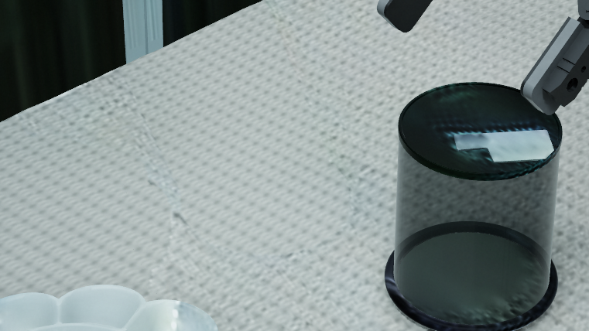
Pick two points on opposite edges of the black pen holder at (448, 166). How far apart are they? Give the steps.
Physical size ≈ 7.9 cm
Edge pixels: (396, 204), (554, 209)
Size in the image = sqrt((554 - 396)^2 + (209 - 204)^2) = 158 px
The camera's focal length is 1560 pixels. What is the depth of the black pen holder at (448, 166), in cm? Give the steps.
Distance from the camera = focal length * physical size / size in the image = 1560 * 7.9 / 158 = 78.0 cm
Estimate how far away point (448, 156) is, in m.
0.75
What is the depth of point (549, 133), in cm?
76.7
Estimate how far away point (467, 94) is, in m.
0.80
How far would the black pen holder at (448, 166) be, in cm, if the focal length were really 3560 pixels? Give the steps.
Distance from the camera = focal length * physical size / size in the image = 3560 * 7.9 / 158 = 178.0 cm
